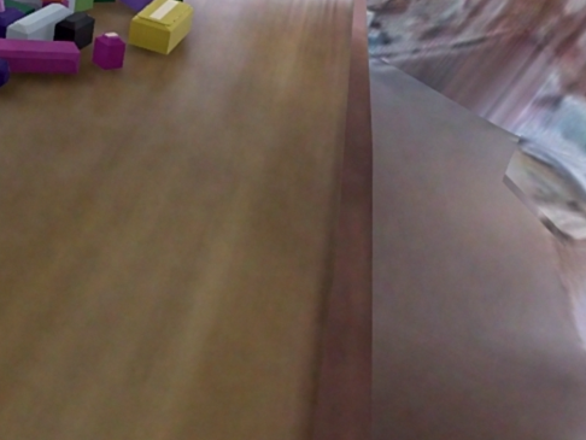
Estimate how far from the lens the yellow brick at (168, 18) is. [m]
0.382 m
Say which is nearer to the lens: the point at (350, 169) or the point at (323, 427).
the point at (323, 427)
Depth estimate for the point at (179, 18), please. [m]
0.388 m
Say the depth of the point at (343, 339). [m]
0.263 m
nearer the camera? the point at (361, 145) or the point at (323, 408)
the point at (323, 408)
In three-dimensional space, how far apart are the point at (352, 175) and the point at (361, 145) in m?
0.027 m
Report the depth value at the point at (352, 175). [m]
0.348 m
